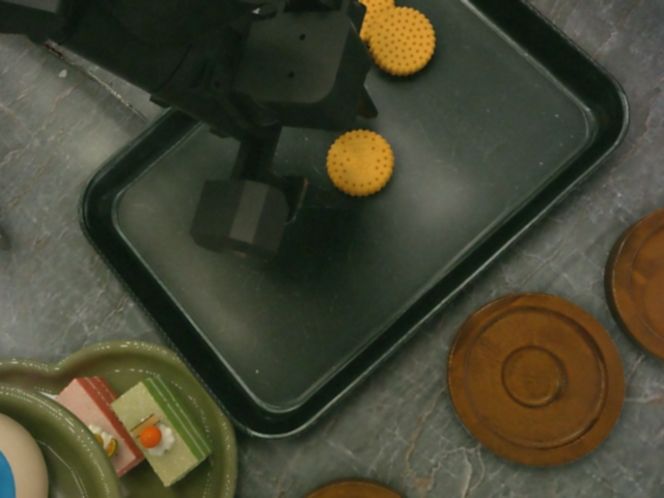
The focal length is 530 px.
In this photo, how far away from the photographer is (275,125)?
288 mm

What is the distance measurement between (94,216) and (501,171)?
296 mm

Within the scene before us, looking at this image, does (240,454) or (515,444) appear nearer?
(515,444)

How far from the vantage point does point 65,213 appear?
0.41m

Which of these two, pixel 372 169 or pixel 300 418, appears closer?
pixel 300 418

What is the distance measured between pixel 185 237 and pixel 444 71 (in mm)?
228

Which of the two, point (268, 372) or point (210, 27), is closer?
point (210, 27)

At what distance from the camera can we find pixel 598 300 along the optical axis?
0.37 metres

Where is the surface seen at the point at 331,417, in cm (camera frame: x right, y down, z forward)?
(-0.1, 11.6, 36.7)

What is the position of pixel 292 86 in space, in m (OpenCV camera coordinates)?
(-0.019, -0.077, 0.252)

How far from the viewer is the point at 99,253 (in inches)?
14.68

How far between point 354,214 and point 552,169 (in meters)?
0.14

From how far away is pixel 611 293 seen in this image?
0.36 meters

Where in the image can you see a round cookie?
[371,161]

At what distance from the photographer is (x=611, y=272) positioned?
0.36 meters

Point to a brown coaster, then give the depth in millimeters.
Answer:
(516, 362), 359 millimeters

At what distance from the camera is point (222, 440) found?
0.35 m

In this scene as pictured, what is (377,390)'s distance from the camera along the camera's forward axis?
368mm

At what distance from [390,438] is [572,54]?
11.47 inches
